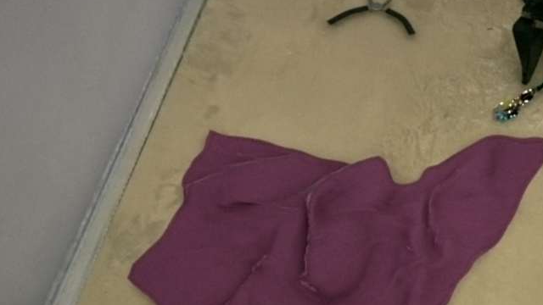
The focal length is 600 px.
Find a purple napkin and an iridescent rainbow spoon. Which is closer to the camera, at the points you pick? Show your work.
Purple napkin: at (293, 253), depth ≈ 62.1 cm
Iridescent rainbow spoon: at (503, 114), depth ≈ 70.2 cm
Comparison: 62.1 < 70.2
Answer: purple napkin
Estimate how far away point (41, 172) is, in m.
0.609
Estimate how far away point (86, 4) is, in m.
0.640
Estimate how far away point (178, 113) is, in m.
0.754
